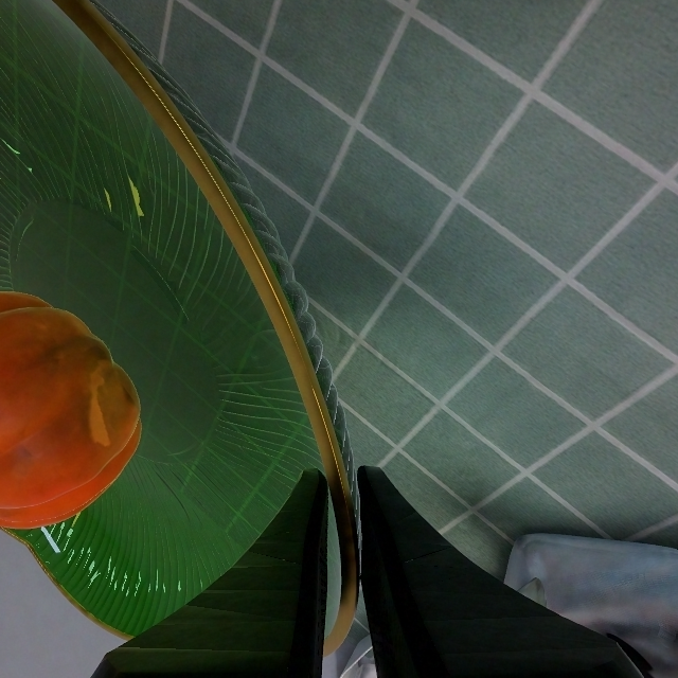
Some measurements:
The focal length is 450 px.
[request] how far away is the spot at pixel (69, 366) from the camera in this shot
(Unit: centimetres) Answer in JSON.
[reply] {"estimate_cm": 13.7}
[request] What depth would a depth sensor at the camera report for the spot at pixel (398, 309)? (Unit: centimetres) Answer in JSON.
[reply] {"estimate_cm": 19.4}
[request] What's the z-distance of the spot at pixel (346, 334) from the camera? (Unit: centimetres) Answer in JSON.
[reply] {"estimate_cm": 21.3}
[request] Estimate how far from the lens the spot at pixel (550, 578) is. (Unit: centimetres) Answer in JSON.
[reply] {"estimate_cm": 19.8}
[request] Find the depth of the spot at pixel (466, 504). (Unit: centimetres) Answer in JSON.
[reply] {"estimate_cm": 22.2}
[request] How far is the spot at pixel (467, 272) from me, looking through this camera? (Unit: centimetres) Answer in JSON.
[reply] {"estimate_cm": 17.2}
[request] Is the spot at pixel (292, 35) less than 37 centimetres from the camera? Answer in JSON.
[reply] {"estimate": true}
